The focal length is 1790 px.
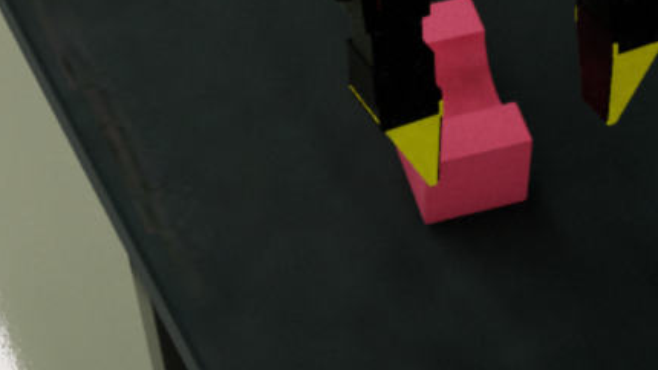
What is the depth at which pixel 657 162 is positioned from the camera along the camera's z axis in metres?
0.716

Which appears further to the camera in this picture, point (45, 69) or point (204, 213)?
point (45, 69)

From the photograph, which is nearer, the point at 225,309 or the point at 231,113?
the point at 225,309

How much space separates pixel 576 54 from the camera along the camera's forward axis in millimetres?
751

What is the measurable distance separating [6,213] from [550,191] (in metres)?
1.005

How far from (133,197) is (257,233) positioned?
0.174 feet

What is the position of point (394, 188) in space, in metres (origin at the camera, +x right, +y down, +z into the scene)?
(0.026, 0.002, 0.713)

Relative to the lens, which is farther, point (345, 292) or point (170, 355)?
point (170, 355)

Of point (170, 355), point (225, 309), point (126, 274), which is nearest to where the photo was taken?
point (225, 309)

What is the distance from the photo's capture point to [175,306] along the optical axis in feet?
2.245

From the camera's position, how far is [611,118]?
649 millimetres

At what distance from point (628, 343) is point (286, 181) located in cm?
15.0

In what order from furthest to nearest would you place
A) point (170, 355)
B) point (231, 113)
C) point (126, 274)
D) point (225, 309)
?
point (126, 274), point (170, 355), point (231, 113), point (225, 309)

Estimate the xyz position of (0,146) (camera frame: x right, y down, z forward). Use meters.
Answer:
(-0.307, -0.037, 1.685)

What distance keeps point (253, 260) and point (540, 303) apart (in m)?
0.112

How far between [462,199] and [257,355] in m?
0.101

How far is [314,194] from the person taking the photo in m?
0.712

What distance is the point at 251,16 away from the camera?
0.769 m

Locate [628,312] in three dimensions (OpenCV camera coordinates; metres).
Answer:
(0.113, 0.048, 0.675)

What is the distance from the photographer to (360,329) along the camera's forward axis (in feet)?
2.212

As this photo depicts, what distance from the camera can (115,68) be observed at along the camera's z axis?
754 mm

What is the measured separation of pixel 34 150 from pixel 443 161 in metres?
1.059

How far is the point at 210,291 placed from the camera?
2.253 ft
